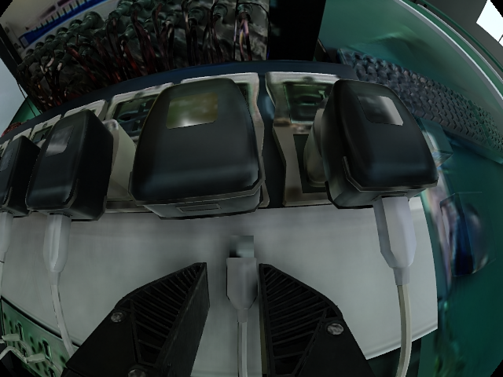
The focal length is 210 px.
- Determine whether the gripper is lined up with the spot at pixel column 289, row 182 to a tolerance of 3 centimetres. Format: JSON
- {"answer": false}
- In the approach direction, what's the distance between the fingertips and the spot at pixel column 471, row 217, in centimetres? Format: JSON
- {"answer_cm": 4.4}
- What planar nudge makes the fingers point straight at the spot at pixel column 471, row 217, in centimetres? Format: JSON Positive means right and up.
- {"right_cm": 24.3, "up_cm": 1.0}
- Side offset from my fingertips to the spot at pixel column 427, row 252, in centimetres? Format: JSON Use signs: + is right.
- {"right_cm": 11.9}
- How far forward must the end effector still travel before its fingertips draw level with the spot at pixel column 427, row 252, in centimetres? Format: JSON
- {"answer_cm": 0.6}
